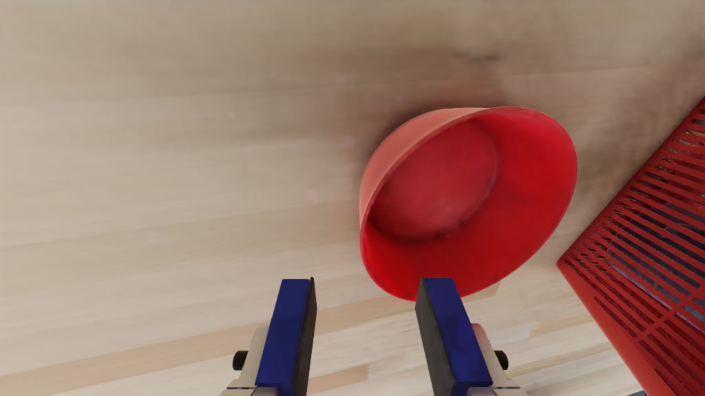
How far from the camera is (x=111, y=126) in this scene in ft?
0.404

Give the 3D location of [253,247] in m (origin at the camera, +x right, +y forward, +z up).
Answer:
(-0.063, 0.174, -0.032)

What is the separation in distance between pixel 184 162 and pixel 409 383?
13.43 inches

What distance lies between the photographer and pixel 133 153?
0.429 ft

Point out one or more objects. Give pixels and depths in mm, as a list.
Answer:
- red bowl (474, 192): 188 mm
- red basket (661, 337): 177 mm

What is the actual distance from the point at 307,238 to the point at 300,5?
5.01 inches

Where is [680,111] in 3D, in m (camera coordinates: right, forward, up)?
(0.236, 0.196, 0.062)

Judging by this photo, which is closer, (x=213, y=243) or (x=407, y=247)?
(x=213, y=243)

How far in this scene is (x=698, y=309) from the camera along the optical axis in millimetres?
166

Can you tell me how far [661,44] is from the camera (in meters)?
0.164

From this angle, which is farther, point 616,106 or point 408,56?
point 616,106

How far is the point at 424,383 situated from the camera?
33.3 centimetres

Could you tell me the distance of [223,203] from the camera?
154 mm

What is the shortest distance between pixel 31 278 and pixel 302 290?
0.172 metres

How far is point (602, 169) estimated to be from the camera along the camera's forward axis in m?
0.208

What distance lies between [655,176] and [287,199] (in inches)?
11.80

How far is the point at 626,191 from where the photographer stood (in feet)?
0.727
